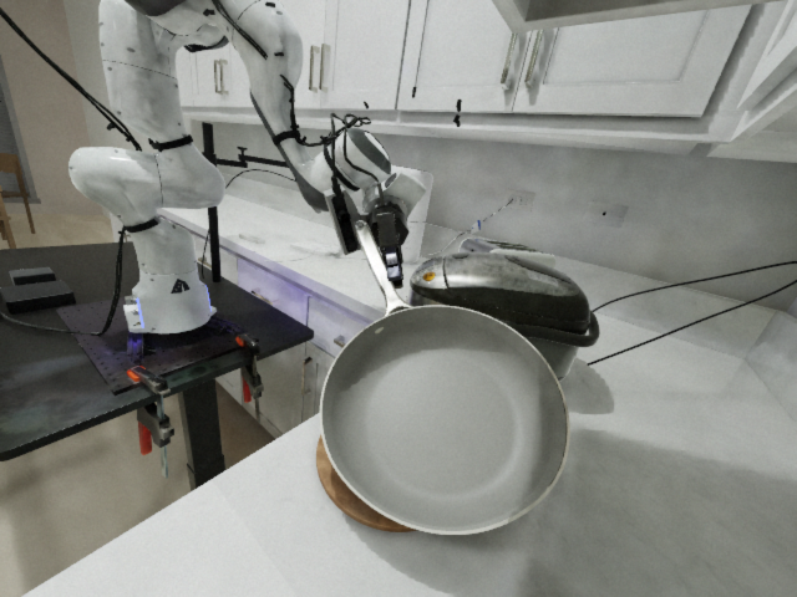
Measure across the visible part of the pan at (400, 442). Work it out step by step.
True size ≈ 26.1 cm
Edges: (343, 346), (547, 494)
Size in the image = √((547 - 343)² + (494 - 346)²) = 252 px
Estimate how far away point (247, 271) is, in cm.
119.4
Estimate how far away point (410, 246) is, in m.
1.22
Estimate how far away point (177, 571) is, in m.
0.24
